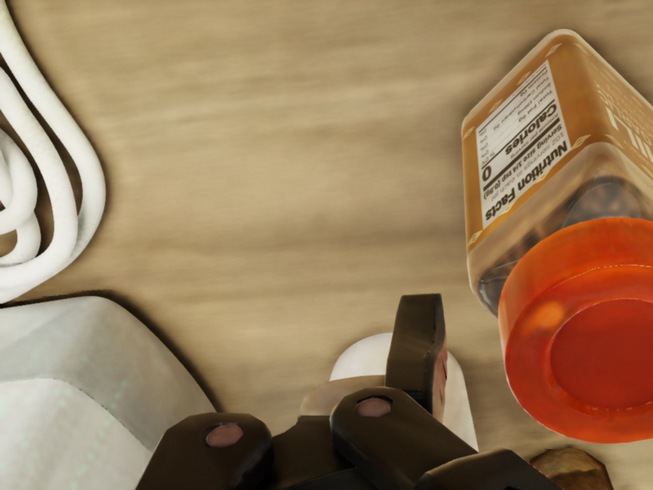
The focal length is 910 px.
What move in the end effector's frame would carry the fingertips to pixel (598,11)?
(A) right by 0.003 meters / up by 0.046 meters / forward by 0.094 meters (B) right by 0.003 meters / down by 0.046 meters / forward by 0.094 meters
(A) right by 0.003 meters / up by 0.046 meters / forward by 0.094 meters

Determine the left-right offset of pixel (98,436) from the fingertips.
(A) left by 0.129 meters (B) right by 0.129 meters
(A) left by 0.129 meters

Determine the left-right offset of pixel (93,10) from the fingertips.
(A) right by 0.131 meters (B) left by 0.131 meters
(B) left by 0.131 meters

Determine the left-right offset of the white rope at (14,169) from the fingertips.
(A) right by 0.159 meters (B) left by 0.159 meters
(B) left by 0.159 meters

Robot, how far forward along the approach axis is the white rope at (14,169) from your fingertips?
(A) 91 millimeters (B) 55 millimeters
(A) 91 millimeters

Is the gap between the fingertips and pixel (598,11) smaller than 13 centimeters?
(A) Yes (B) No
(A) Yes

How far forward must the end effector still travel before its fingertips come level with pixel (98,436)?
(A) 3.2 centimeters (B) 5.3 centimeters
(B) 5.3 centimeters

